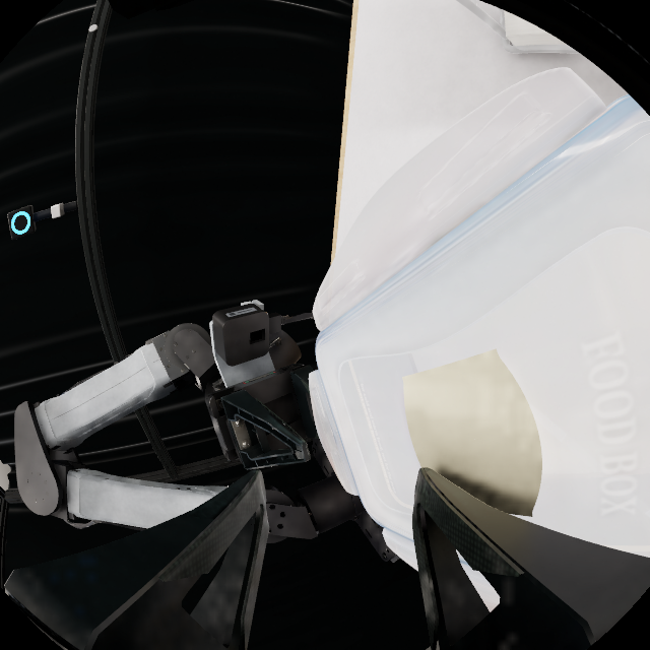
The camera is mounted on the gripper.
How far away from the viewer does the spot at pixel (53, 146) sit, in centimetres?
The camera is 47.7 cm from the spot at pixel (53, 146).
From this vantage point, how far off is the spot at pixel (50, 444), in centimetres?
Approximately 19.2 cm.
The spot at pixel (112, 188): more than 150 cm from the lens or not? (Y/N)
N
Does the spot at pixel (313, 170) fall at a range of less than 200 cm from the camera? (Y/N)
Y
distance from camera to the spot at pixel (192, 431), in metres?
It's roughly 1.229 m from the lens.
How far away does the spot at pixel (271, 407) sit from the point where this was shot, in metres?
Close to 0.245 m.
